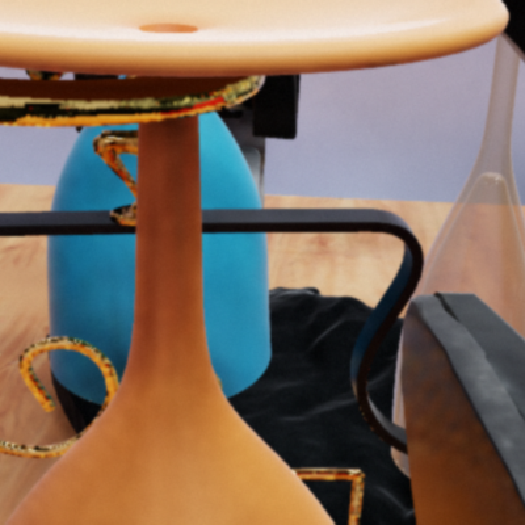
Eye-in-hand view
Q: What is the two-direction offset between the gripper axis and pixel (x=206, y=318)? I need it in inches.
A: To line the gripper up with pixel (x=206, y=318) in its own frame, it should move 0.3 inches to the left and 2.8 inches down.
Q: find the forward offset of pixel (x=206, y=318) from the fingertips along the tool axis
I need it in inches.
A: 7.6 inches along the approach axis.
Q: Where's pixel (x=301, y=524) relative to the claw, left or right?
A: From what I can see, right.
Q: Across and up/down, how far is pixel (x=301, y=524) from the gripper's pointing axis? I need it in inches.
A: It's 0.5 inches to the right and 1.2 inches down in the gripper's frame.
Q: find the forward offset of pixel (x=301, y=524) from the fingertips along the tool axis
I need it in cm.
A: About 2.0 centimetres, forward only.
